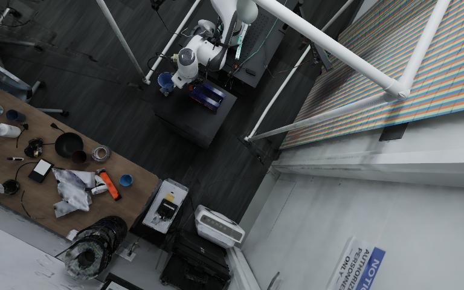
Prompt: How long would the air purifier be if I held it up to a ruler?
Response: Approximately 0.4 m

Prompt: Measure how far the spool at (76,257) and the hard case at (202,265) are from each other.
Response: Approximately 0.9 m

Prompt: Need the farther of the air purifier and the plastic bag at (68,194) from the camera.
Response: The air purifier

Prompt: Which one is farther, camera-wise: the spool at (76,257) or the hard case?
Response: The hard case

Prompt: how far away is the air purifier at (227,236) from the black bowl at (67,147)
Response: Approximately 1.3 m

